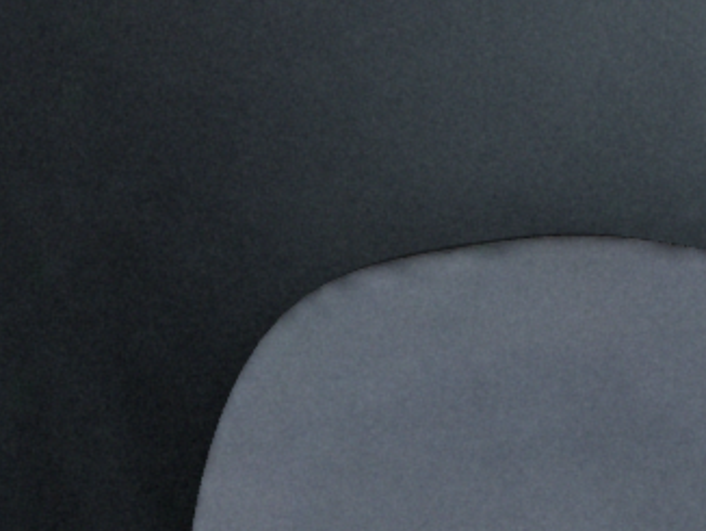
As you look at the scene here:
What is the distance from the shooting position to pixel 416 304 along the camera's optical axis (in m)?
0.077

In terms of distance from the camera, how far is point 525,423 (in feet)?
0.250

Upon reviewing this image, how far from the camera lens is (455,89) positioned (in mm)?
121

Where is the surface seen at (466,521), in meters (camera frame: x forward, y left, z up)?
(0.077, -0.008, -0.018)

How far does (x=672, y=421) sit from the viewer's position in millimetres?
76

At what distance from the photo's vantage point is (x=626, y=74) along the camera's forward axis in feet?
0.391

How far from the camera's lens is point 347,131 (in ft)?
0.404

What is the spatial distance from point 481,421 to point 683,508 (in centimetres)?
1.5

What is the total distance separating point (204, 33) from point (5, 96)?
2.3 cm

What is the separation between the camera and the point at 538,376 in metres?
0.076

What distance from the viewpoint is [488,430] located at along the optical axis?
0.077 m

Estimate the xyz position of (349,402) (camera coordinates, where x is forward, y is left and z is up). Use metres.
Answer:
(0.078, 0.000, -0.009)

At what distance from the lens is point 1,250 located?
130mm

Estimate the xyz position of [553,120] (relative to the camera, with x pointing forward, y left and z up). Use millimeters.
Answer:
(121, -22, 16)
